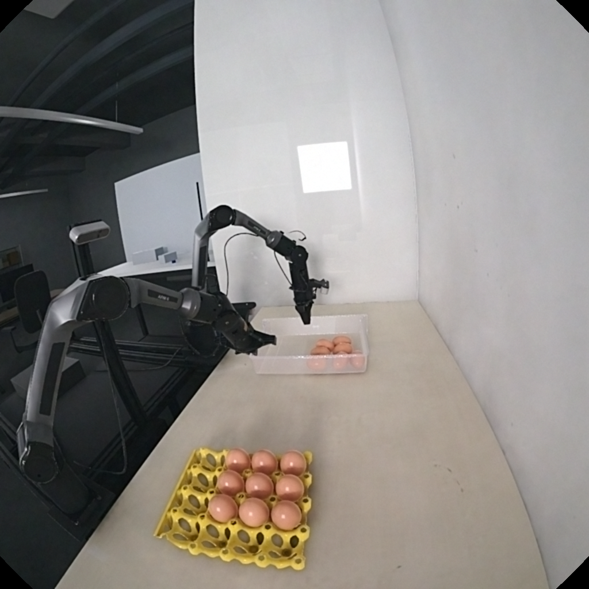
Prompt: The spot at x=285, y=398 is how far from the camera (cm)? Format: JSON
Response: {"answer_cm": 61.5}

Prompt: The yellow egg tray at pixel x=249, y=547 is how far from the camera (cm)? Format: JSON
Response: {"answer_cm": 26.4}

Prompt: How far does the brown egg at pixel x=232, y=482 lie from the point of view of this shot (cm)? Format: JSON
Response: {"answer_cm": 32.8}

